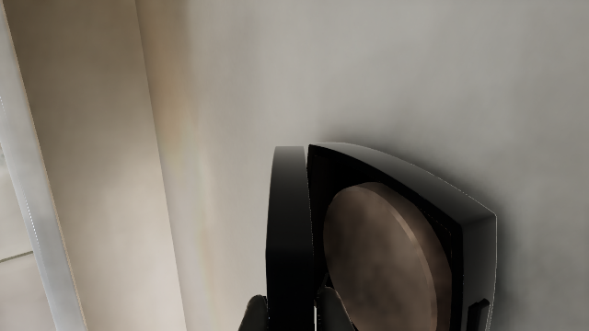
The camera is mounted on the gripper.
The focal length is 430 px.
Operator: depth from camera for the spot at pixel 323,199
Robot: 14.5 cm
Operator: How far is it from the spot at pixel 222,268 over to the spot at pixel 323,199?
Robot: 15.6 cm
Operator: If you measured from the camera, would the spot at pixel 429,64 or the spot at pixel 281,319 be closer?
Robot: the spot at pixel 281,319
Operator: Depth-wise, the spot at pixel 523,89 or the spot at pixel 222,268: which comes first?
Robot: the spot at pixel 523,89
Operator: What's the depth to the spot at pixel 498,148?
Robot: 9.7 cm
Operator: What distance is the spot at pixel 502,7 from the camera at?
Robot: 8.9 cm
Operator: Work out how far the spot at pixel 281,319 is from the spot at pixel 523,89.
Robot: 6.7 cm
